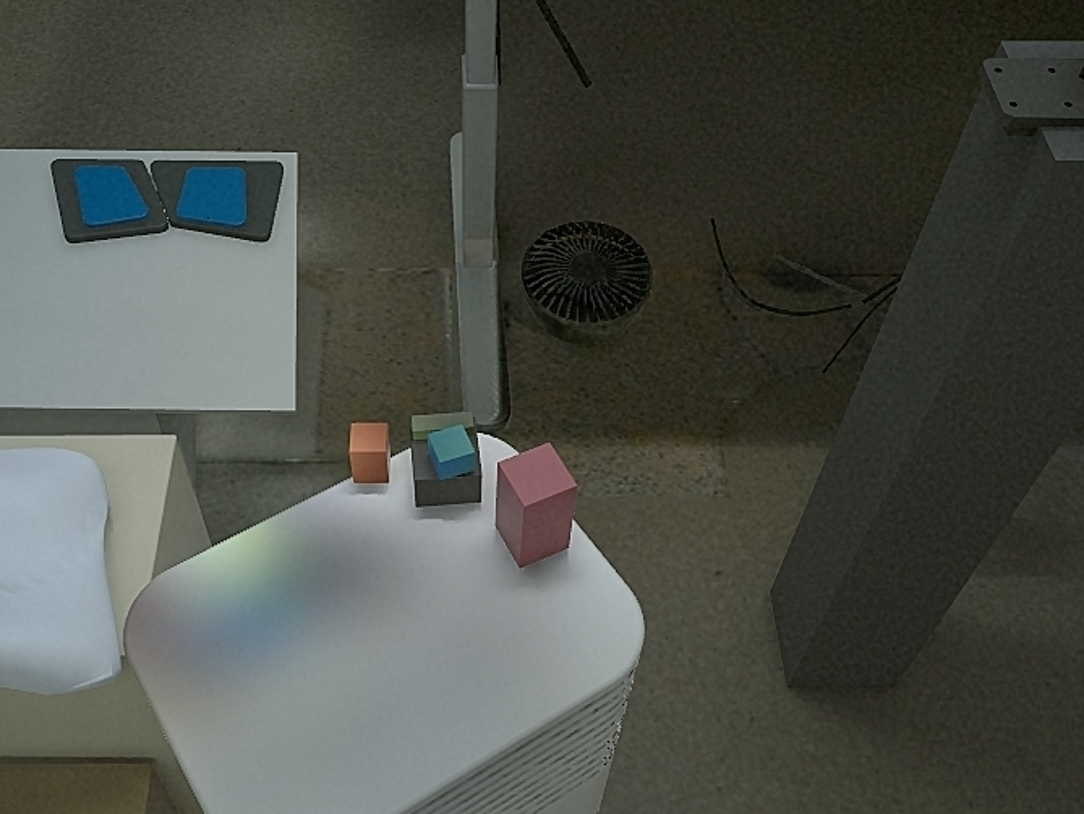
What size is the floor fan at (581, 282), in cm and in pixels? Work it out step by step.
True size ≈ 20.7 cm
Edge pixels: (520, 282), (652, 282)
Size in the image = 652 - 520 = 132 px
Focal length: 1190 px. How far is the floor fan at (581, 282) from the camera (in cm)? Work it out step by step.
Distance from the camera = focal length · true size / size in the image = 1190 · 20.7 / 132 = 186.6 cm
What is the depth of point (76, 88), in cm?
226.4
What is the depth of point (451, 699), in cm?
87.9
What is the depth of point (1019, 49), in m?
0.915
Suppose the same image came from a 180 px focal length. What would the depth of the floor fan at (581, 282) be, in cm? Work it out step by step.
Distance from the camera = focal length · true size / size in the image = 180 · 20.7 / 132 = 28.2 cm
